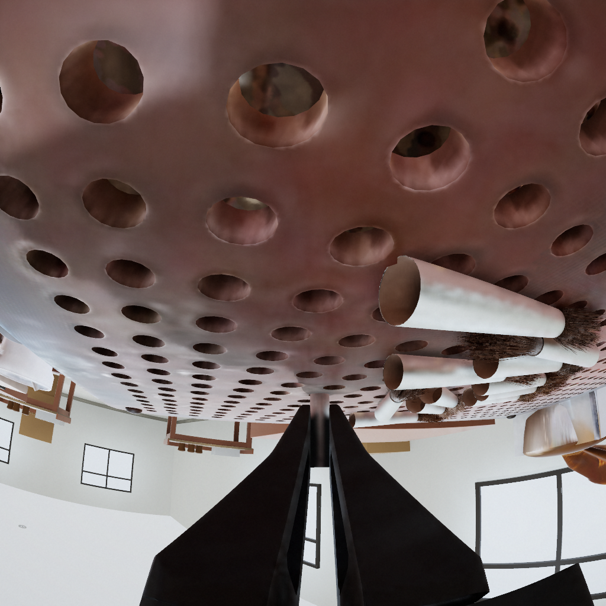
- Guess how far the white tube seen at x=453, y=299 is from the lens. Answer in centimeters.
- approx. 3.4 centimetres
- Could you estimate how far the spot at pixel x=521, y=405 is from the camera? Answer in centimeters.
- approx. 20.6 centimetres
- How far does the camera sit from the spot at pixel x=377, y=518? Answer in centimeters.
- approx. 4.6 centimetres
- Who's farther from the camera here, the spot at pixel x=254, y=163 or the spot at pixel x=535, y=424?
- the spot at pixel x=535, y=424
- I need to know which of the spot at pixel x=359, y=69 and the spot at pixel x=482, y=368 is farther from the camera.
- the spot at pixel x=482, y=368
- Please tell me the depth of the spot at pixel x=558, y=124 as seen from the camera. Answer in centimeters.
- approx. 1.8 centimetres
